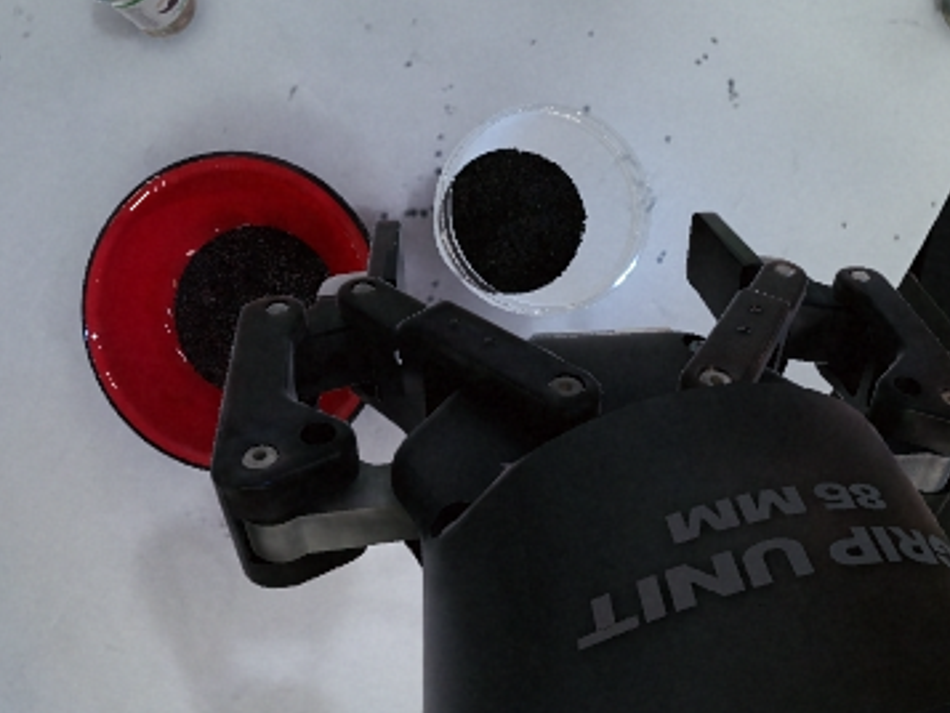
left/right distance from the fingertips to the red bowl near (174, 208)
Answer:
0.163m left
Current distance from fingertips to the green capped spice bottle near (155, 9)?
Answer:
0.253m
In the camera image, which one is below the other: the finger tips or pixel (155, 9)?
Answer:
the finger tips
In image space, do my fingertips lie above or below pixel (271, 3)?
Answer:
below
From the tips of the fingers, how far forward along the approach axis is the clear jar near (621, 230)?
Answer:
0.022m
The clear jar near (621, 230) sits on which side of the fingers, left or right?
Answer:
right
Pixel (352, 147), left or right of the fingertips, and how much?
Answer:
0.073m left
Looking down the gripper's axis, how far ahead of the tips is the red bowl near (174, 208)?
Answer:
0.131m
